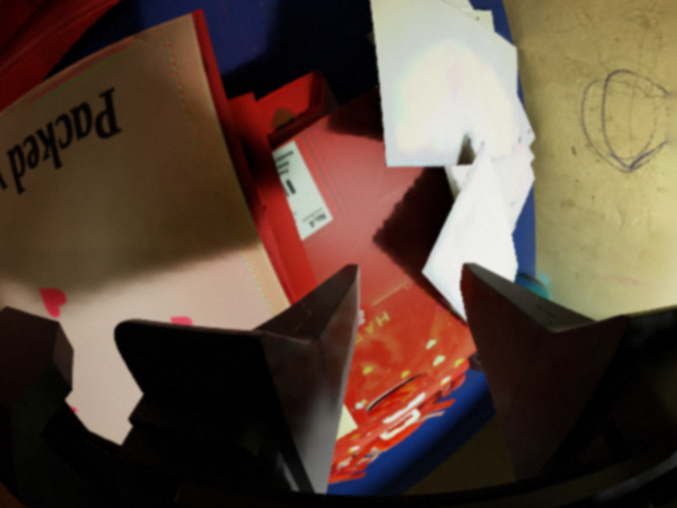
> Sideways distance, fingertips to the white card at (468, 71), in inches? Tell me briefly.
Estimate: 1.7 inches to the right.
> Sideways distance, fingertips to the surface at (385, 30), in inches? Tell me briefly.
Estimate: 0.3 inches to the left.
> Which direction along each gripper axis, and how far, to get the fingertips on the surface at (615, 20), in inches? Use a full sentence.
Shift 7.0 inches to the right, 6.2 inches up and 4.6 inches forward.
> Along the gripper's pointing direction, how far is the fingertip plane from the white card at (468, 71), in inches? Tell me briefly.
4.0 inches ahead.
